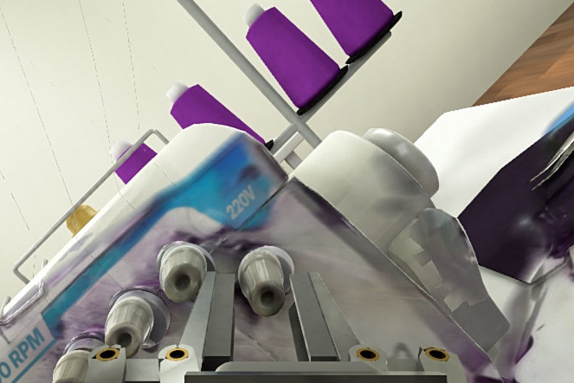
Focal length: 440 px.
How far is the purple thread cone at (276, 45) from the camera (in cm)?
51.2
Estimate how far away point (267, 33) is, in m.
0.498
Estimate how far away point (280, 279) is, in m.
0.191
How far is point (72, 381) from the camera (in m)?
0.181
